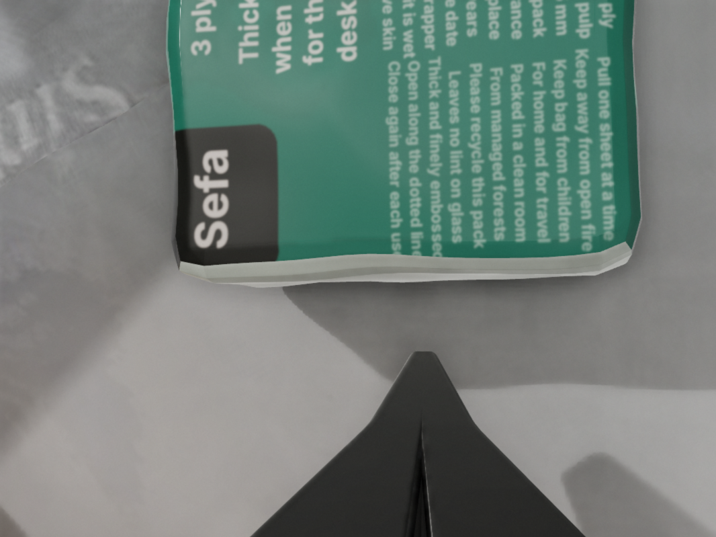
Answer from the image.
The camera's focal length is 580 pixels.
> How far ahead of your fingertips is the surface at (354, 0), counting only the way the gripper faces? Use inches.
1.5 inches
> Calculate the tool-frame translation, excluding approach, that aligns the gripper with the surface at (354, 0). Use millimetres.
14 millimetres to the left and 65 millimetres up
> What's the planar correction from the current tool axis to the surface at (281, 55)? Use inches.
1.1 inches to the left and 2.2 inches up
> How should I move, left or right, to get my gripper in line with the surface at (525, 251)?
right
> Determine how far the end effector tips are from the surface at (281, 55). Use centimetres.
7.1 centimetres
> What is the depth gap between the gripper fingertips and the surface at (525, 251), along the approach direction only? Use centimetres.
0.5 centimetres
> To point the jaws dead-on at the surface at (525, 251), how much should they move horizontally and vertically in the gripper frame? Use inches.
0.8 inches to the right and 1.0 inches up
